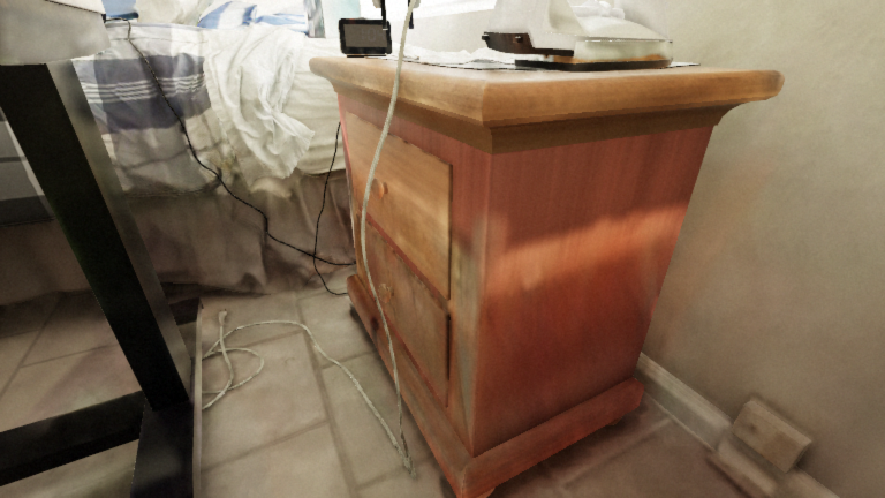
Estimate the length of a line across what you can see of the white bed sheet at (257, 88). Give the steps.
True span ≈ 39.8 cm
Opposite edges: (253, 24), (264, 176)
Span in pixels = √((264 - 253)² + (176 - 24)²) = 152 px
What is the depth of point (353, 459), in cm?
68.2
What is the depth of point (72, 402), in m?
0.784
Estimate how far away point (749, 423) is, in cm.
62.3
